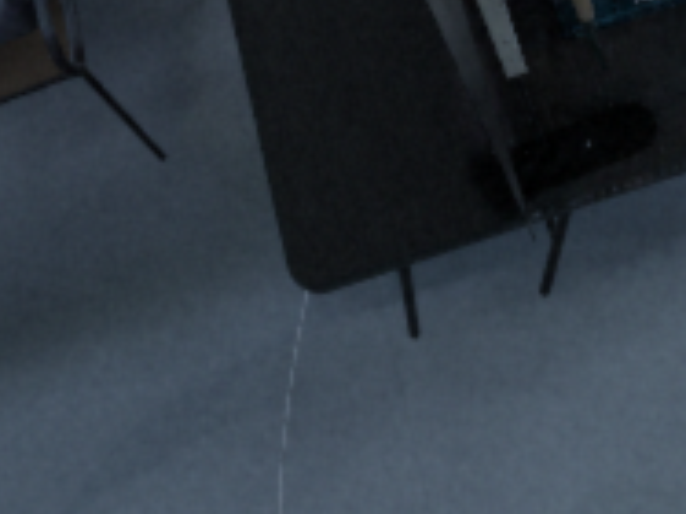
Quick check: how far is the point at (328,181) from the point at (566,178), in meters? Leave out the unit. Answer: 0.34
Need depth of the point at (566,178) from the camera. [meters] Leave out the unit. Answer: 1.84
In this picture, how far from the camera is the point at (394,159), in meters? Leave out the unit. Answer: 1.93
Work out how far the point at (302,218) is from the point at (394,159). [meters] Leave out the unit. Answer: 0.15
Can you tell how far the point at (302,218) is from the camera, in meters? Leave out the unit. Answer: 1.94
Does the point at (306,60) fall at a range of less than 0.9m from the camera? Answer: No.
